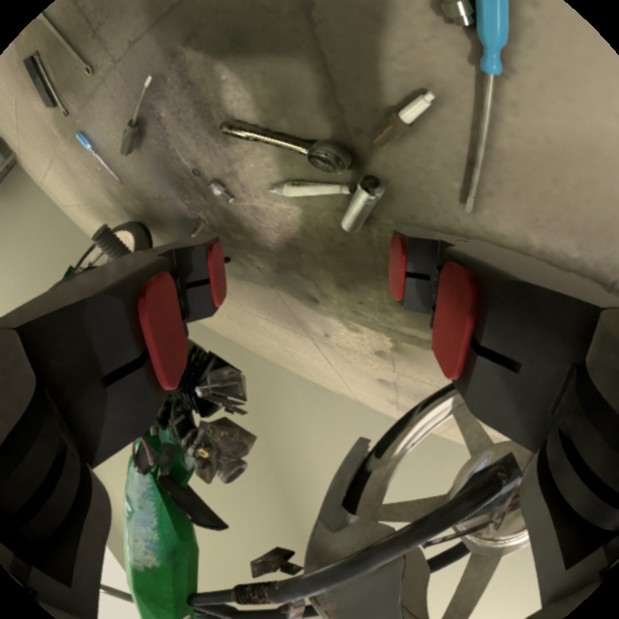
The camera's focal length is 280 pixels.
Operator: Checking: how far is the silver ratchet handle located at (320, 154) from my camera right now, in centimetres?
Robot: About 22.9 centimetres
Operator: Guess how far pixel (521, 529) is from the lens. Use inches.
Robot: About 6.2 inches
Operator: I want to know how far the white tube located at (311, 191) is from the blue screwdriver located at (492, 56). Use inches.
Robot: About 9.1 inches
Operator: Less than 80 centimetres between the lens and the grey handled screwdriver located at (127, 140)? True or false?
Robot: True
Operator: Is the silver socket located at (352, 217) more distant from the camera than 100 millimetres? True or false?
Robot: True
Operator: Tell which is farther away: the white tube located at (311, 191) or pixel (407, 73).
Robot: The white tube located at (311, 191)
